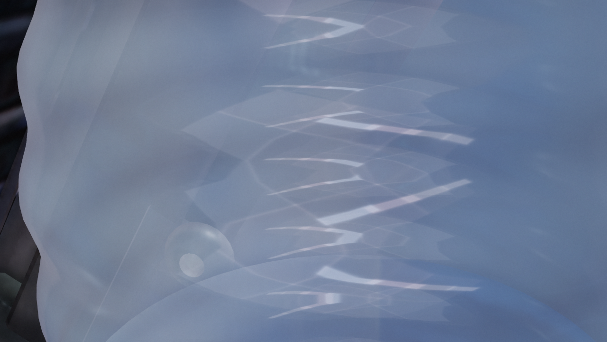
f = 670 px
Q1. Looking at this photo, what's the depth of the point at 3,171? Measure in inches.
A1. ~4.7 in.

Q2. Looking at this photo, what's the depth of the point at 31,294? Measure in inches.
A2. ~5.1 in.

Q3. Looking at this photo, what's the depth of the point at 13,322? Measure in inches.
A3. ~5.3 in.

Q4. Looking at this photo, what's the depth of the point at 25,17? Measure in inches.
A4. ~3.8 in.

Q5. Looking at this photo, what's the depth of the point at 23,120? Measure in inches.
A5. ~4.5 in.

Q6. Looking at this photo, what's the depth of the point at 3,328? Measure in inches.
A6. ~5.4 in.

